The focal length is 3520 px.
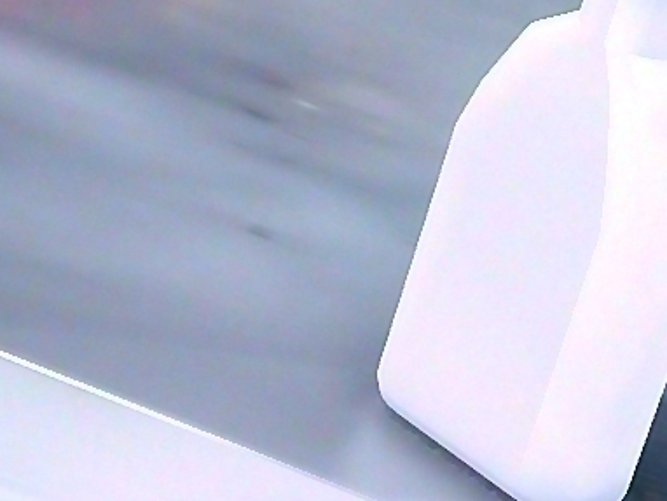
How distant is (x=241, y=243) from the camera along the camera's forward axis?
55.7 cm

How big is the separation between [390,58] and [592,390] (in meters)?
0.158

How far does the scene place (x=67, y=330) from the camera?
51.6 centimetres

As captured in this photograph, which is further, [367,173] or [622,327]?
[367,173]

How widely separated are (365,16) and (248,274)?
0.119m

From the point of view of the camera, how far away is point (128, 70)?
603 millimetres

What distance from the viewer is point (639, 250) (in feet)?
1.592

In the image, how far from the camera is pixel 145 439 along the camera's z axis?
0.494 metres

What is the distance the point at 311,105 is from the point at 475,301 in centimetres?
11.6

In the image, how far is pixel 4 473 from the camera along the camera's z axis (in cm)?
47.5

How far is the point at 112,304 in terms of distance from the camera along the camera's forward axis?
52.7 centimetres

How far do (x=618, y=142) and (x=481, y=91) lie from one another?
1.04 inches

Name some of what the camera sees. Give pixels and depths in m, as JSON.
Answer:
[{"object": "white glue bottle", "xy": [620, 178], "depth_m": 0.483}]

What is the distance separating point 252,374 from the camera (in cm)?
52.0

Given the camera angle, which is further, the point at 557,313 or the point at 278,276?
the point at 278,276

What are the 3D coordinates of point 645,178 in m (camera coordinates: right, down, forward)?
(0.043, -0.010, 0.483)

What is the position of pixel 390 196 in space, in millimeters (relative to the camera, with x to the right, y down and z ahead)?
(9, -9, 589)

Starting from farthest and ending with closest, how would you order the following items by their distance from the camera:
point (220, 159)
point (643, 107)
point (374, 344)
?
point (220, 159) > point (374, 344) > point (643, 107)
